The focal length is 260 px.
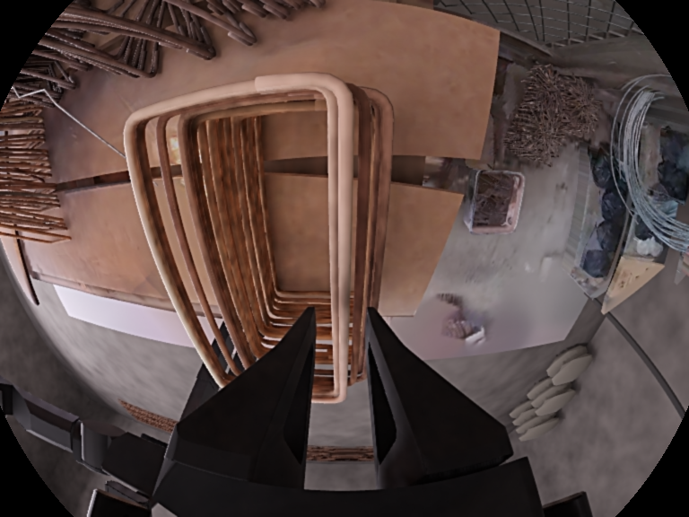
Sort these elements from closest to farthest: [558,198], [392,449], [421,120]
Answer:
[392,449]
[421,120]
[558,198]

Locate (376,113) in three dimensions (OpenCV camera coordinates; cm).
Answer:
(1.4, -6.2, 9.8)

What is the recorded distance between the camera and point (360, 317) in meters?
0.142

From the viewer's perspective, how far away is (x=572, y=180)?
3.778 ft

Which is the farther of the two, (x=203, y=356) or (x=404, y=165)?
(x=404, y=165)

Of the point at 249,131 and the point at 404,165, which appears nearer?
the point at 249,131

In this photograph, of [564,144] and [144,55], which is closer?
[144,55]

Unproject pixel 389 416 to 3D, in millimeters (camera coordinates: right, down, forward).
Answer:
(17, 58, 82)

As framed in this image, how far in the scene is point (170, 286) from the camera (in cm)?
11.7

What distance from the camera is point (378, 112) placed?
9.7 centimetres

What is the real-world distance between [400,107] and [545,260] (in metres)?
1.856

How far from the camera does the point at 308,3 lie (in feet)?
0.457

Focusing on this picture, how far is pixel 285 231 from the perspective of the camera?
0.250 m

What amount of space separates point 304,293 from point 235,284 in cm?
12.1

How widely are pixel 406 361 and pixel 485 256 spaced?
159.4cm

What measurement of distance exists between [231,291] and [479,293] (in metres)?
1.712

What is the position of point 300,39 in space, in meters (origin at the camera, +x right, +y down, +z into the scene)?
(-0.038, -0.187, 0.162)

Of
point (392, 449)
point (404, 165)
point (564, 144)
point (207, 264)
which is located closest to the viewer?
point (392, 449)

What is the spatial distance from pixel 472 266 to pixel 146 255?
157.4 cm

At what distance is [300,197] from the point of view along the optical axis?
0.233m

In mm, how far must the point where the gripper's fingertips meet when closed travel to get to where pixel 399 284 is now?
183

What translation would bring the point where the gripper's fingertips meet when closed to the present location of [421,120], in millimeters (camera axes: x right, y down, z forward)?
(69, -147, 89)

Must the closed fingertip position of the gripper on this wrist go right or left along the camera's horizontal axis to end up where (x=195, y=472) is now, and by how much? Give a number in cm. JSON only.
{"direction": "left", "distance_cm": 2.4}

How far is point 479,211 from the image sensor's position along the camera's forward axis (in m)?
1.196

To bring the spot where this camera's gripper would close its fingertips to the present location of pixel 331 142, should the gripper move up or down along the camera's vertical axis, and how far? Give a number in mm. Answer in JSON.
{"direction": "up", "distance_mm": 66}

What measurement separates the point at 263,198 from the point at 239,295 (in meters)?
0.097

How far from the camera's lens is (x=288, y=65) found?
0.174m
